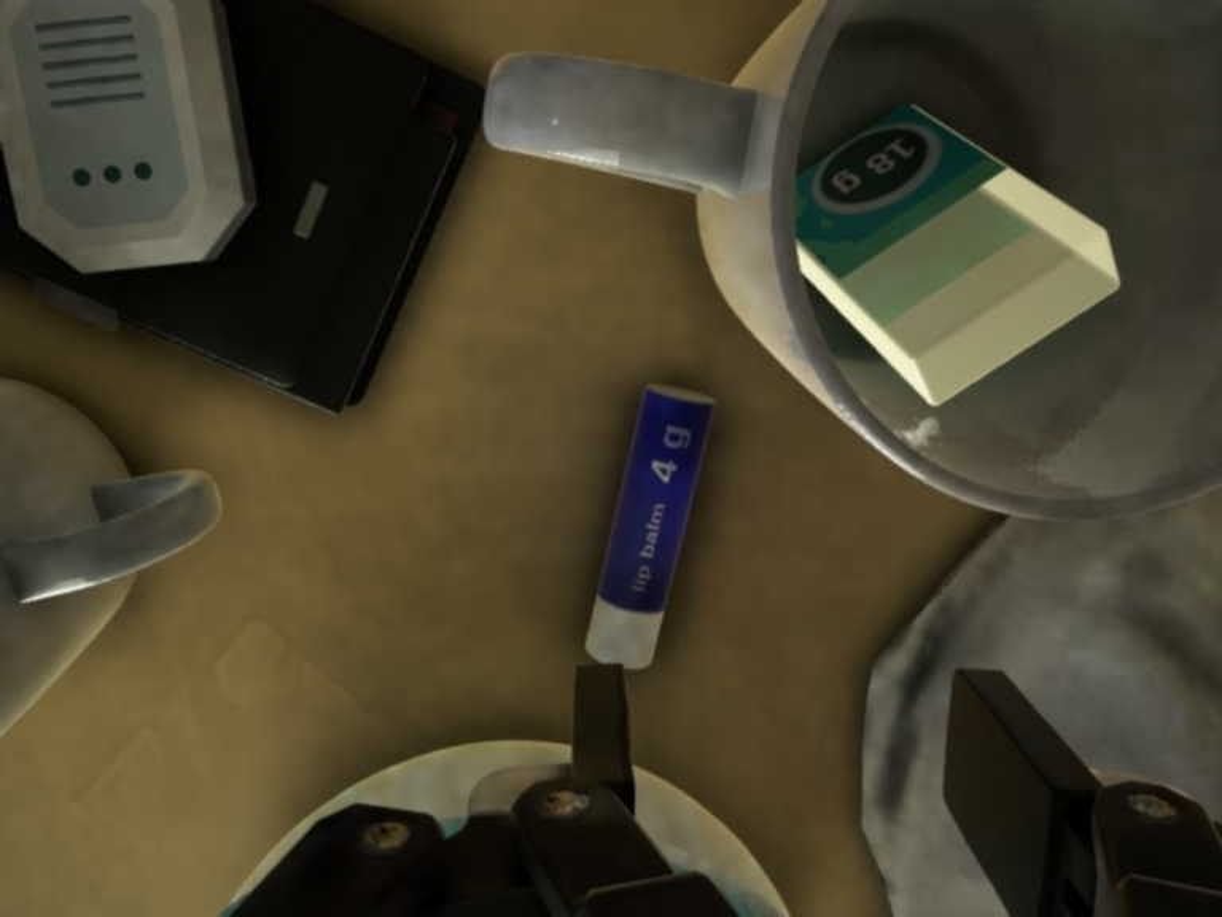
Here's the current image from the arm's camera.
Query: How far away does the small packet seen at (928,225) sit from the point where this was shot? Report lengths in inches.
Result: Depth: 8.6 in.
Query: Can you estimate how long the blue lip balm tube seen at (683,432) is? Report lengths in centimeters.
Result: Looks like 4.8 cm.
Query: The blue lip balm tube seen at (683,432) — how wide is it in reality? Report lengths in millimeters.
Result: I'd say 16 mm.
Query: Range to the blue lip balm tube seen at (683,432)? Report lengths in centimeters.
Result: Maybe 25.8 cm.
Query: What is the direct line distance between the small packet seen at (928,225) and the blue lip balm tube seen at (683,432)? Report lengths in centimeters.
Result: Straight line: 7.1 cm.
